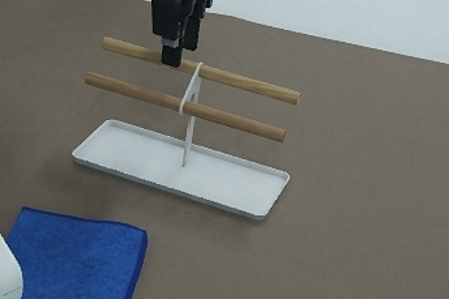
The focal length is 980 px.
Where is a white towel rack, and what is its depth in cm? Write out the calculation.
Pixel: (192, 182)
Endpoints: (167, 191), (206, 65)
Size in pixels = sqrt((206 - 167)^2 + (191 - 65)^2) = 132 px
Actual size: about 15.0 cm
Distance = focal length * actual size / size in pixels = 980 * 15.0 / 132 = 111.4 cm
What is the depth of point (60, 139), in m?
1.205
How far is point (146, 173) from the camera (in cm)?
116.3
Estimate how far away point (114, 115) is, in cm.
126.9
